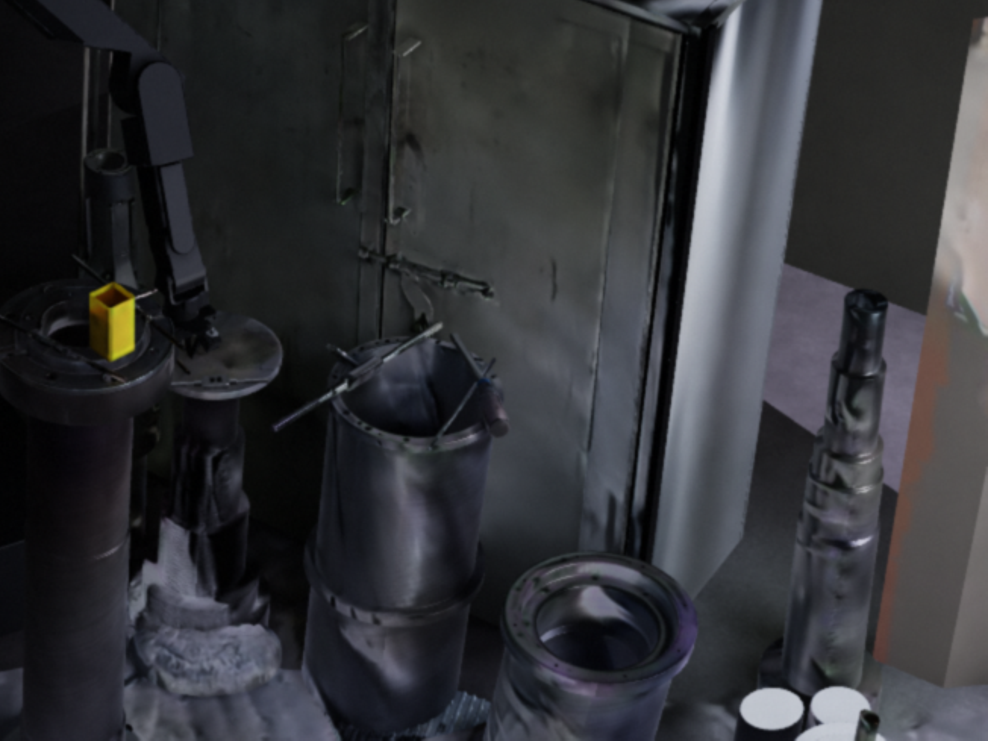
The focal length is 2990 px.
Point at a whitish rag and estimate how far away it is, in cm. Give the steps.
Position in the image: (184, 658)
Opposite edges: (196, 695), (204, 632)
Size in the image = √((204 − 196)² + (695 − 632)²) = 64 px
Physical size ≈ 11.4 cm
Depth = focal length × physical size ÷ size in the image = 2990 × 11.4 ÷ 64 = 532.6 cm
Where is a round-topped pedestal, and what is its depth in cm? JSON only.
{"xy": [191, 559], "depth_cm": 524.8}
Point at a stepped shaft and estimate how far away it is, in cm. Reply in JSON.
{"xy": [840, 528], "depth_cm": 506.2}
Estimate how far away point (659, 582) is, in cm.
500.6
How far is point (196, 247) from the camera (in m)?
4.901
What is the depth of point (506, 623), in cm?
490.5
